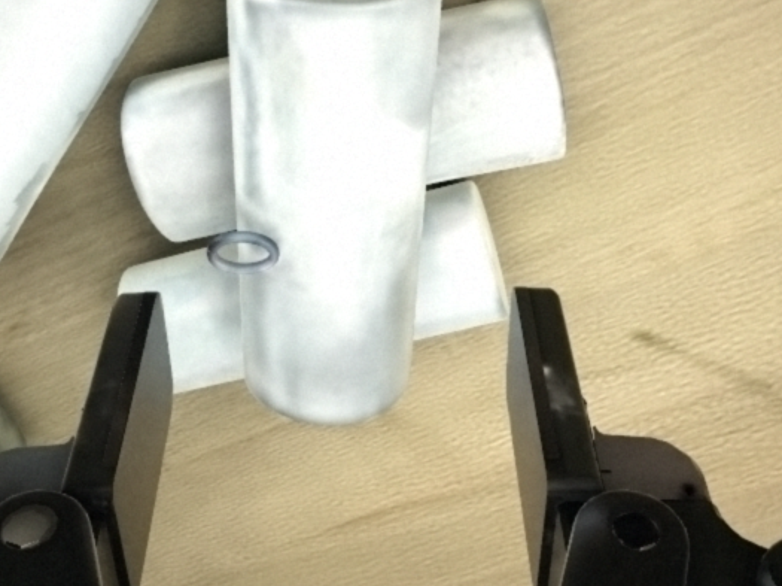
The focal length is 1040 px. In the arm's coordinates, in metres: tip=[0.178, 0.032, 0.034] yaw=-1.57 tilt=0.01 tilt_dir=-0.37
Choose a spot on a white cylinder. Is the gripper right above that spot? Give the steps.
White cylinder: pixel (297, 112)
Where the gripper would land: (345, 263)
Gap right in the image ~ -0.007 m
Gap up in the image ~ 0.026 m
Image right, in the arm's axes = (cos(yaw), sin(yaw)) = (cos(-1.57), sin(-1.57)) = (0.001, -1.000)
Image up, in the arm's axes = (-sin(yaw), cos(yaw)) = (1.000, 0.001)
Move = gap right * image right + gap up * image up = -0.007 * (0.001, -1.000) + 0.026 * (1.000, 0.001) = (0.026, 0.007) m
Target = tip + move = (0.178, 0.032) + (0.026, 0.007) = (0.204, 0.039) m
Length of the move = sqrt(0.026**2 + 0.007**2) = 0.027 m
Lined up (within 0.02 m)? 0.027 >= 0.02, so no
